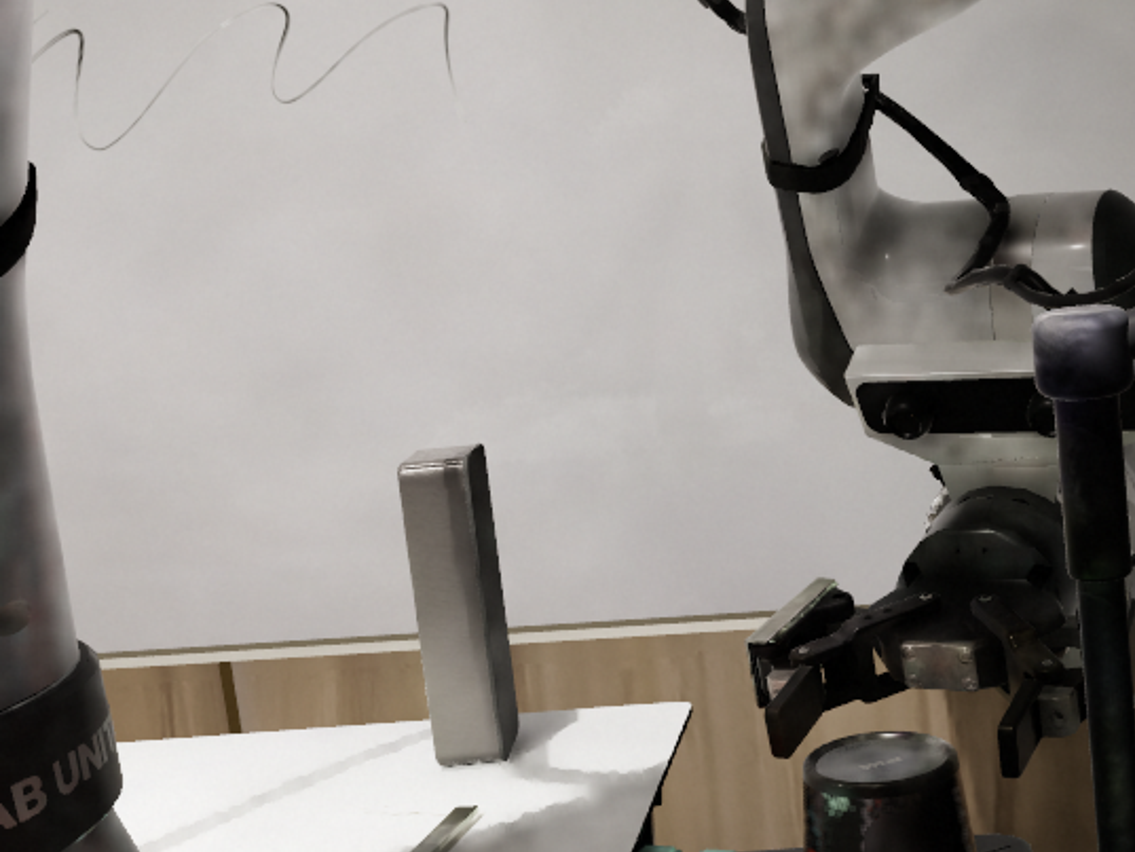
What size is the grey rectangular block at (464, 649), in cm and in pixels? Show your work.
Real size ≈ 12.9 cm
Endpoints: (439, 448), (479, 763)
Size in pixels = √((479 - 439)² + (763 - 448)²) = 318 px
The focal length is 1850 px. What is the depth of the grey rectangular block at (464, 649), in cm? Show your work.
Distance = focal length × real size / size in pixels = 1850 × 12.9 / 318 = 75.0 cm
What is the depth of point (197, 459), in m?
1.13
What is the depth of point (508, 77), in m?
1.06
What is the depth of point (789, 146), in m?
0.82
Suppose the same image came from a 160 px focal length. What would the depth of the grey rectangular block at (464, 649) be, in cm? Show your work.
Distance = focal length × real size / size in pixels = 160 × 12.9 / 318 = 6.5 cm
